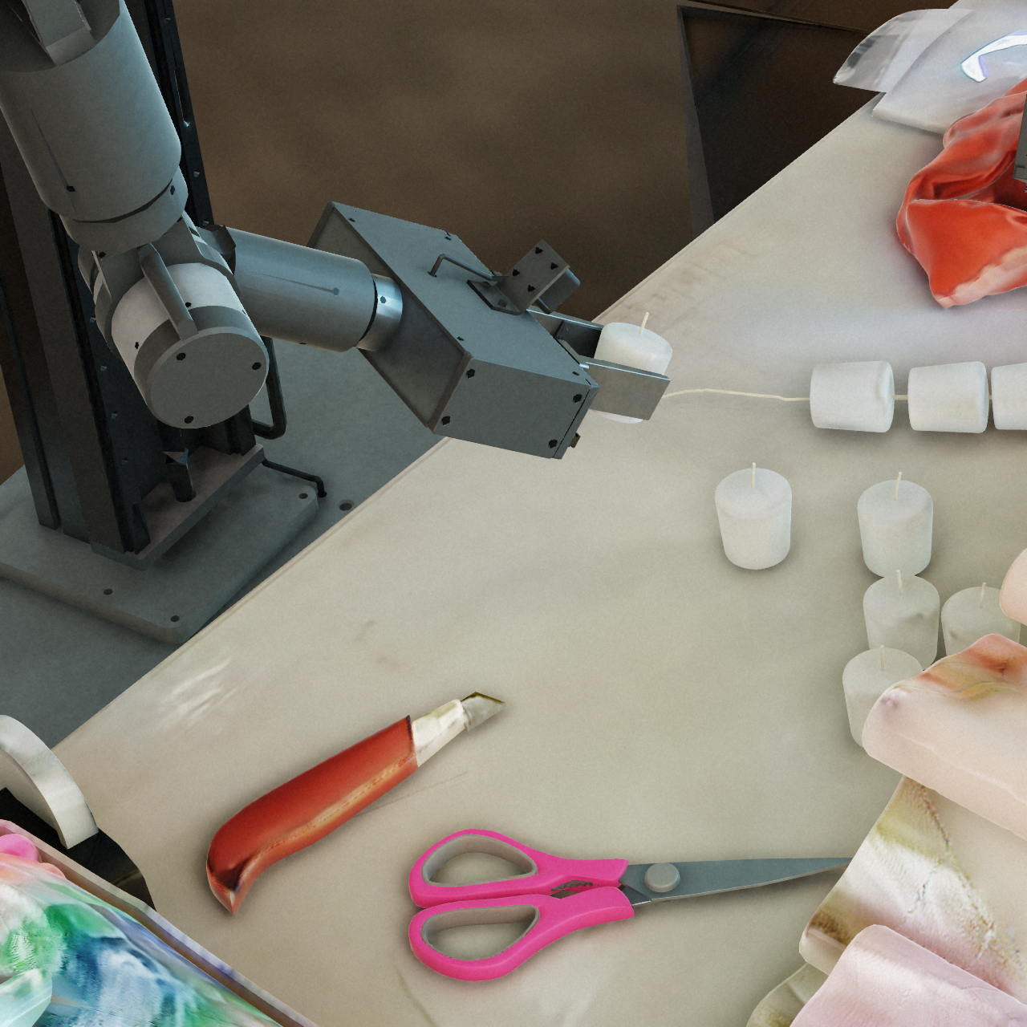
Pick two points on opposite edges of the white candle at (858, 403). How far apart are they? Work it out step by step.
True size ≈ 3.7 cm
Endpoints: (858, 362), (858, 430)
Size in pixels = 430 - 362 = 68 px
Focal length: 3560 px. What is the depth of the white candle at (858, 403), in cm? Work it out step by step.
Depth = focal length · true size / size in pixels = 3560 · 3.7 / 68 = 193.7 cm
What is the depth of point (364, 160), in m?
3.477
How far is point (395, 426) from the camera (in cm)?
260.9
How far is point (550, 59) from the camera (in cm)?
358.2
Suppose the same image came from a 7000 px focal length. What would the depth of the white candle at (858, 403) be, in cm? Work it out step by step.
Depth = focal length · true size / size in pixels = 7000 · 3.7 / 68 = 380.9 cm
